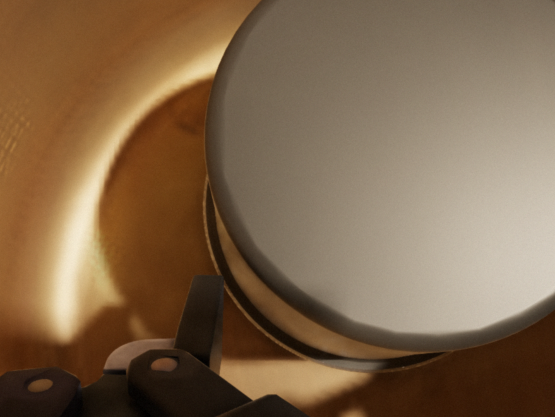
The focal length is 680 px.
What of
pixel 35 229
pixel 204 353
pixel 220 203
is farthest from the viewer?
pixel 35 229

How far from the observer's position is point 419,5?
149 mm

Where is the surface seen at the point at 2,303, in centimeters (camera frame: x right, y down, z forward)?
(-8.0, 2.7, 19.7)

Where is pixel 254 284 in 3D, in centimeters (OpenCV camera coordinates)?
(-0.6, 1.8, 16.1)

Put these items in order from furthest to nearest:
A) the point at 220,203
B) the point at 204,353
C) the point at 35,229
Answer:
the point at 35,229 > the point at 220,203 > the point at 204,353

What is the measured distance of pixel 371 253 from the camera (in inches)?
5.47

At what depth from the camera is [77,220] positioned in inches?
8.61

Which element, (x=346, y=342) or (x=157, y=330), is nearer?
(x=346, y=342)

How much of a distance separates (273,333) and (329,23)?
103 mm

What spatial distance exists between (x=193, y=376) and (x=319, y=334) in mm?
56

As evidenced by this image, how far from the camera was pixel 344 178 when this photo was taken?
0.142 meters

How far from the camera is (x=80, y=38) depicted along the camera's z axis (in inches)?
7.35

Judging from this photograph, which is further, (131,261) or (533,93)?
(131,261)

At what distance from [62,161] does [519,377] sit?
0.517ft

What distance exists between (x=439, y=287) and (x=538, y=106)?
44 mm

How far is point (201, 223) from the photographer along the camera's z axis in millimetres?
221

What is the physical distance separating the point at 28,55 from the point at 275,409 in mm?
118

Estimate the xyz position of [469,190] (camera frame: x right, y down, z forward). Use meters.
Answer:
(0.040, -0.004, 0.142)

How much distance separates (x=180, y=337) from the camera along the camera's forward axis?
0.126 m

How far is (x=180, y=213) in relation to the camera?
0.728 ft

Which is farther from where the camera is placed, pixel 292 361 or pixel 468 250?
pixel 292 361

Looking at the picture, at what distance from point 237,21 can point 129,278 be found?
92mm

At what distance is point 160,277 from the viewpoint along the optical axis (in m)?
0.218
